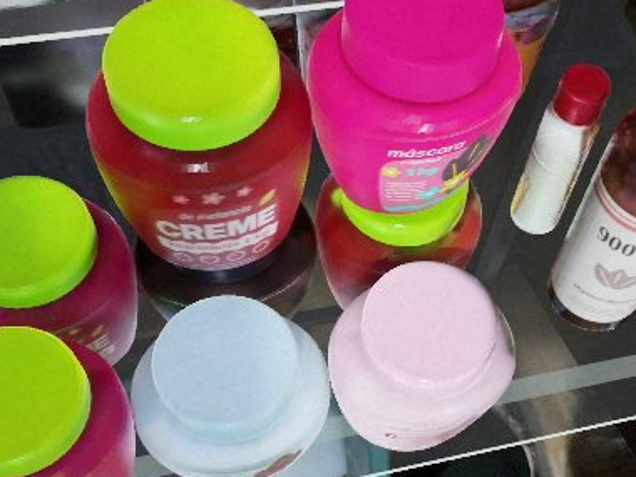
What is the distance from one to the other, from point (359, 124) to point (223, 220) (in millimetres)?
91

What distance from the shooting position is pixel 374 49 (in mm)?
465

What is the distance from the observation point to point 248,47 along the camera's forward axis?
46.2 cm

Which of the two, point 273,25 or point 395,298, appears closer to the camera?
point 395,298

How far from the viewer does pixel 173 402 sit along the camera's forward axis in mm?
519

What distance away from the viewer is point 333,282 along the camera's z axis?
2.181 feet

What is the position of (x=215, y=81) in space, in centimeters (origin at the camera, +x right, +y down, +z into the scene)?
(-5.0, -7.7, 45.0)

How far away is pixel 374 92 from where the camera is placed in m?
0.486

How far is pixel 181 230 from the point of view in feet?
1.662

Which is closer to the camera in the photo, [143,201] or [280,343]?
[143,201]

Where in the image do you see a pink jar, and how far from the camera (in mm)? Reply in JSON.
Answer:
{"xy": [389, 171], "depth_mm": 523}

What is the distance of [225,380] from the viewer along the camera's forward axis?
1.729 feet

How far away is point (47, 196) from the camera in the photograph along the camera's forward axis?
59.2cm

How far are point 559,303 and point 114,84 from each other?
1.345 ft

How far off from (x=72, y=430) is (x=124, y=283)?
12.3 cm

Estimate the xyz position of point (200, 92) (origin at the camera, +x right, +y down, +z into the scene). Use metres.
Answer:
(-0.057, -0.070, 0.446)

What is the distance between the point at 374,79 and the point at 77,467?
28.1cm
